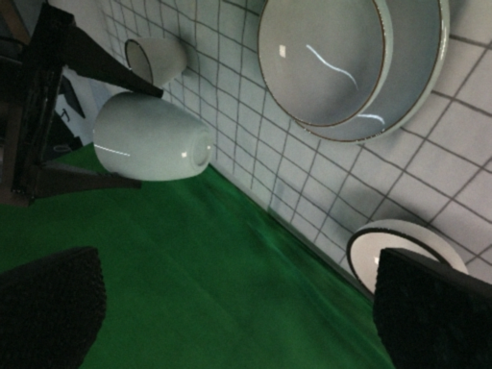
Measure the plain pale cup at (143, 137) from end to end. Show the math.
Real size ≈ 9.0 cm
Endpoints: (94, 127), (212, 151)
Size in pixels = sqrt((212 - 94)^2 + (151 - 127)^2) = 120 px
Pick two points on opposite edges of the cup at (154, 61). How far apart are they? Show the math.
Real size ≈ 9.5 cm
Endpoints: (126, 61), (187, 61)
Size in pixels = 187 - 126 = 61 px
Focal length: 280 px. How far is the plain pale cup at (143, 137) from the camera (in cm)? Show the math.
Depth = focal length * real size / size in pixels = 280 * 9.0 / 120 = 21.0 cm
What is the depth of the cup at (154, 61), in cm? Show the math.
Depth = focal length * real size / size in pixels = 280 * 9.5 / 61 = 43.6 cm
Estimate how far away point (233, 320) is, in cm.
39.1
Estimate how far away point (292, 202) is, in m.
0.428
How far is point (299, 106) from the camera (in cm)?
28.7
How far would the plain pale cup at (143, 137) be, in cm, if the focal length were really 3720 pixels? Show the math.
Depth = focal length * real size / size in pixels = 3720 * 9.0 / 120 = 279.0 cm
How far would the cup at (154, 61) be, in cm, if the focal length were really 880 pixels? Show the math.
Depth = focal length * real size / size in pixels = 880 * 9.5 / 61 = 137.0 cm
